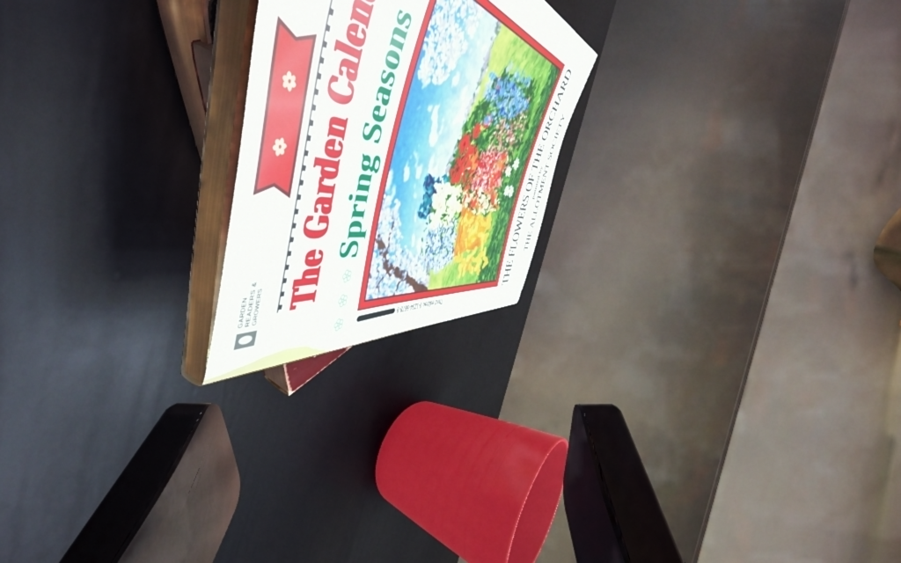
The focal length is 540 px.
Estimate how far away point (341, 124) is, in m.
0.14
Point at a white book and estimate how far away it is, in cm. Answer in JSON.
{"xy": [383, 140], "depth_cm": 16.2}
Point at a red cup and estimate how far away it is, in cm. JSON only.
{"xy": [447, 471], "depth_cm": 25.6}
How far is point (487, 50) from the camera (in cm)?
18.9
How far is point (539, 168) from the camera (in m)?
0.27
